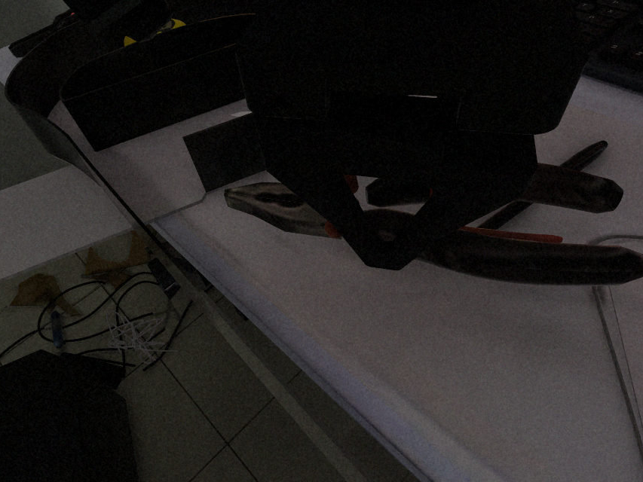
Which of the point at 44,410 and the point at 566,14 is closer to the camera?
the point at 566,14

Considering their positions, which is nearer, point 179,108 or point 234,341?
point 234,341

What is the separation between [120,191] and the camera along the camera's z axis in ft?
1.025

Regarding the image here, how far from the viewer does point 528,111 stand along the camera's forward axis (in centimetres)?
7.7

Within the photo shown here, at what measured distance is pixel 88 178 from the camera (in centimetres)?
32.7

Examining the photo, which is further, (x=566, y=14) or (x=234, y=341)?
(x=234, y=341)

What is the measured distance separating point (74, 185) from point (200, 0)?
261 millimetres

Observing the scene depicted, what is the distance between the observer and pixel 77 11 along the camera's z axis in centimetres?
12.3

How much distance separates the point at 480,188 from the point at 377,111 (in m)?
0.031

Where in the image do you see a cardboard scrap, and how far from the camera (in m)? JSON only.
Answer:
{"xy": [29, 295], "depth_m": 1.174}

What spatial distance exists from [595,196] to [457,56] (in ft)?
0.404

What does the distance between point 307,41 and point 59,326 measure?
1.242 m

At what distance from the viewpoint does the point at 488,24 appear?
0.082m

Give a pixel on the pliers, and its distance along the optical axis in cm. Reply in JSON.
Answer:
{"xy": [567, 265], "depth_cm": 14.7}

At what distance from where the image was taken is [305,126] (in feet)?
0.321

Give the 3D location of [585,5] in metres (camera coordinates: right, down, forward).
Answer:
(0.238, -0.212, 0.386)

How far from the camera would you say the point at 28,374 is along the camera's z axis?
0.757 metres

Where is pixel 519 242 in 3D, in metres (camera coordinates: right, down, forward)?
(0.070, 0.001, 0.151)

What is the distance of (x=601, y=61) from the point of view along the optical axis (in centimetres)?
34.1
